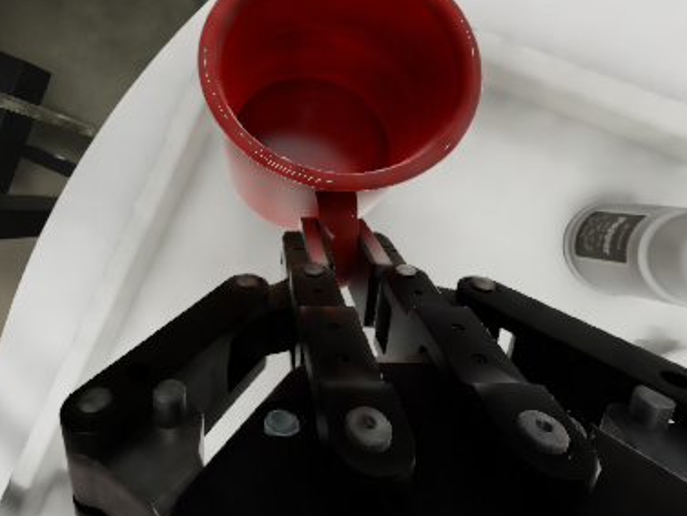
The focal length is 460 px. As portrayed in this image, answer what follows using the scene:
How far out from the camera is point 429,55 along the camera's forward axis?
0.170 meters

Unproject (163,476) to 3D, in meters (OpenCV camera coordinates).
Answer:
(-0.030, 0.035, 0.076)

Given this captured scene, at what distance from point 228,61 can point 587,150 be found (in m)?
0.183

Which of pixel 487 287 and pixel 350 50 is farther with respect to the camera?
pixel 350 50

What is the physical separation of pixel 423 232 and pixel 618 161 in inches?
3.79

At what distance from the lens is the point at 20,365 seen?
0.261 metres

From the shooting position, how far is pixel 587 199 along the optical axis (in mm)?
251

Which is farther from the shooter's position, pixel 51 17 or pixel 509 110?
pixel 51 17

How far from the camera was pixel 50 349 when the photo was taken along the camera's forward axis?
0.260m

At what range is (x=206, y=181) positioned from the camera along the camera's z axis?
0.807ft

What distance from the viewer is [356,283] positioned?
0.509ft

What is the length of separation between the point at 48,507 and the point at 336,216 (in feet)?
0.865

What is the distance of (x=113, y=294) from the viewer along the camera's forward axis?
0.226 m

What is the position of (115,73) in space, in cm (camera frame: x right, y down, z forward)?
(-53.2, -43.0, 93.5)

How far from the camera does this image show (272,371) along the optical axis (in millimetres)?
258

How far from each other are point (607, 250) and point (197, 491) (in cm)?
20.1

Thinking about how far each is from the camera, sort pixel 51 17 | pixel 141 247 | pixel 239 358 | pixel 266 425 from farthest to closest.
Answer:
pixel 51 17 → pixel 141 247 → pixel 239 358 → pixel 266 425
